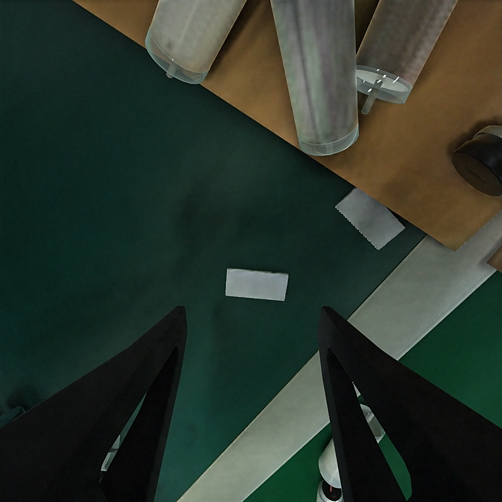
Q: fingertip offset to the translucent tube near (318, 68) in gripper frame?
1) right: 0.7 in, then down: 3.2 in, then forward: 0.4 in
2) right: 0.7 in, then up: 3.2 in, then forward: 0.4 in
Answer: 2) right: 0.7 in, then up: 3.2 in, then forward: 0.4 in
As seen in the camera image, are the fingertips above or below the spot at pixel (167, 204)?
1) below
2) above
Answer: 1) below
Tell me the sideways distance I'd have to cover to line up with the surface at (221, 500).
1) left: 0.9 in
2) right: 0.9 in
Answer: 1) left: 0.9 in
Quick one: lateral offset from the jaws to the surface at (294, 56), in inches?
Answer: Right: 0.4 in
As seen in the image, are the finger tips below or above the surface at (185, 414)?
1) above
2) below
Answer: 1) above
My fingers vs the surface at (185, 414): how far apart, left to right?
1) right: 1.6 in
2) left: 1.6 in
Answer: 2) left: 1.6 in
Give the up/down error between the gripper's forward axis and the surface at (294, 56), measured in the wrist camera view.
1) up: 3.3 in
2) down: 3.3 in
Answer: 1) up: 3.3 in
